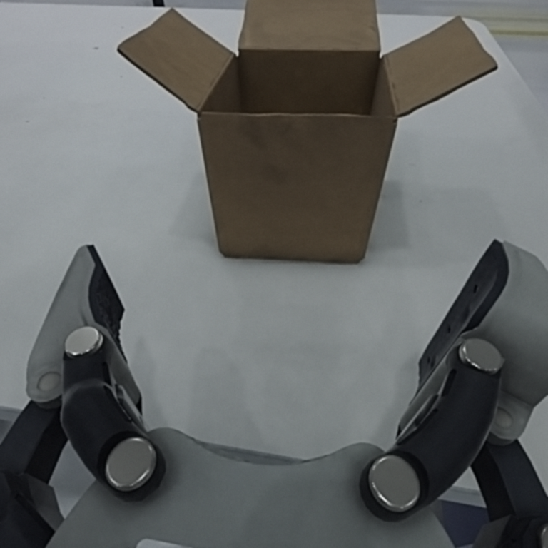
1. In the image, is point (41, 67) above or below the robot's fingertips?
above
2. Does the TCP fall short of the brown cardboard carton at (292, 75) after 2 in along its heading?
yes
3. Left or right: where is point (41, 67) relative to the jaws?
left
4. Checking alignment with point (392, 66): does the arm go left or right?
right
